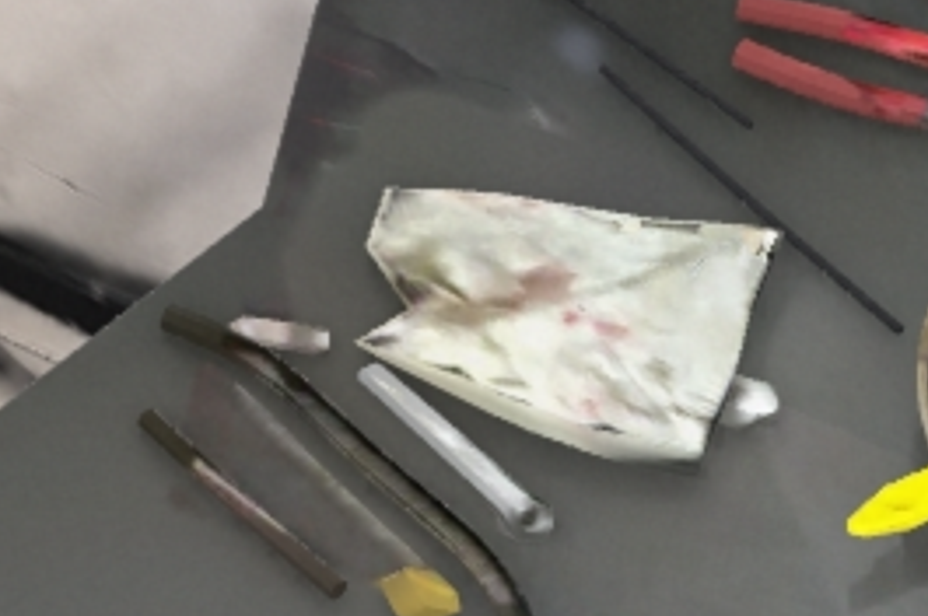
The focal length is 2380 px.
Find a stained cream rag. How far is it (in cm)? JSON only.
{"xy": [558, 278], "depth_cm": 101.0}
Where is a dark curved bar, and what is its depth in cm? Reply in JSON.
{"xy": [218, 344], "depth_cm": 104.5}
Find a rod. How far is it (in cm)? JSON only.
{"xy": [152, 428], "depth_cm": 102.8}
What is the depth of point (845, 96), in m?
1.072
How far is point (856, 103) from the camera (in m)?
1.071
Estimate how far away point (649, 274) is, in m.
1.004
